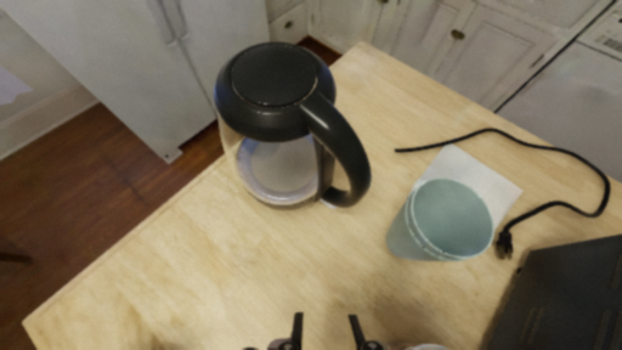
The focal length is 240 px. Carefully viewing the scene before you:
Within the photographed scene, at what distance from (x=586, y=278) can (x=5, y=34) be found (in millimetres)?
2134

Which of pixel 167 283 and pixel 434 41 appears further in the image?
pixel 434 41

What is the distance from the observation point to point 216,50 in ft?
3.821

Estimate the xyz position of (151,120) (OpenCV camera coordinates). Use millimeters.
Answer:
(-752, -254, 1128)

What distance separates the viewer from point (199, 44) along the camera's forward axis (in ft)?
3.534

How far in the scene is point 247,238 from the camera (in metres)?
0.378

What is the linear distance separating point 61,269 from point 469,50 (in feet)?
7.533

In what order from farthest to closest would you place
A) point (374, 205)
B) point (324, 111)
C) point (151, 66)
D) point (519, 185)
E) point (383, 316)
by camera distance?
point (151, 66), point (519, 185), point (374, 205), point (383, 316), point (324, 111)

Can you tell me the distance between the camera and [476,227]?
273 millimetres

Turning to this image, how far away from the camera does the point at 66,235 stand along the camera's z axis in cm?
123.0

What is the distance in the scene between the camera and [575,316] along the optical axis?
0.242 metres

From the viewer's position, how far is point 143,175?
1.388m

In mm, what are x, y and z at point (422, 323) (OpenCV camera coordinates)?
(156, 209, 336)

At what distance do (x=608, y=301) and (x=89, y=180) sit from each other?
191.9 cm

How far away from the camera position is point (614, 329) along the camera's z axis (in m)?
0.206

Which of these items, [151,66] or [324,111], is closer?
[324,111]

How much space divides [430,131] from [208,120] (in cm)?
127.1
